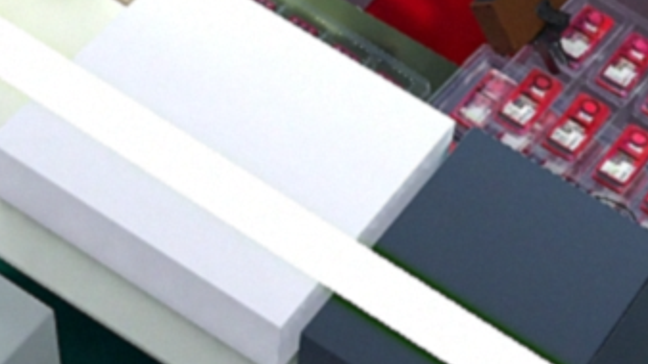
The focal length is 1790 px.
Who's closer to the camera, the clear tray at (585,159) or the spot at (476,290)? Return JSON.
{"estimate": "spot at (476,290)"}
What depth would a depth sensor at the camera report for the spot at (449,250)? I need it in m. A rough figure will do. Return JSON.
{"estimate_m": 2.0}
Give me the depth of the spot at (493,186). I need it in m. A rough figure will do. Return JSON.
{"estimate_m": 2.0}
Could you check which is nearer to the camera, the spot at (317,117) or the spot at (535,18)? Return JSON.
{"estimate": "spot at (317,117)"}
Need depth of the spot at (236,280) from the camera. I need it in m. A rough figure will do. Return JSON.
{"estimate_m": 1.9}
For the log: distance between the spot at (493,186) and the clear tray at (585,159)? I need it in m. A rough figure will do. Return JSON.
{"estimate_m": 0.4}
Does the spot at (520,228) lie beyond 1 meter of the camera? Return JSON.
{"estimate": true}
